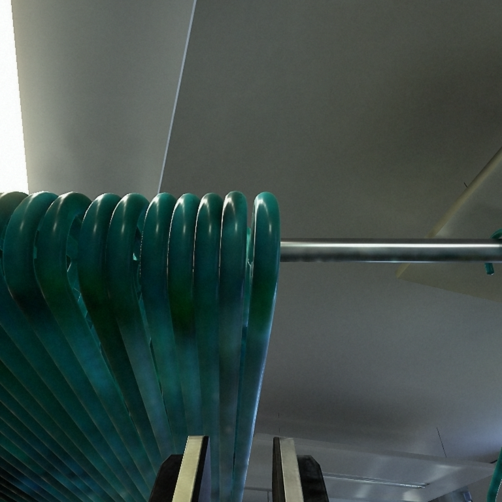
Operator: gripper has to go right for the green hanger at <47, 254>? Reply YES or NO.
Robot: NO
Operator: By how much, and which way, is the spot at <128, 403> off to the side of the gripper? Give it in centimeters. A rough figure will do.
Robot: I'd say 5 cm left.
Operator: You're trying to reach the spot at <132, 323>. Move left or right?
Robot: I'd say left.
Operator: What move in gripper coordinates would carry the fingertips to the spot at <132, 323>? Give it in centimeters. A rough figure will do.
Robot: You'd move 4 cm left, 4 cm up and 2 cm forward.
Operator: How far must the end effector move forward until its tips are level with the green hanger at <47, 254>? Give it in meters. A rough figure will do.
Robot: Approx. 0.01 m.
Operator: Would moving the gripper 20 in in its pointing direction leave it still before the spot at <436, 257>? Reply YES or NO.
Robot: NO
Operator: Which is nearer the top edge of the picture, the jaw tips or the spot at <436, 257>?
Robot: The spot at <436, 257> is nearer the top of the picture than the jaw tips.
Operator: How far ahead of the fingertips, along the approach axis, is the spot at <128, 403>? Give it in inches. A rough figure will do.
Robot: Around 2 in forward.
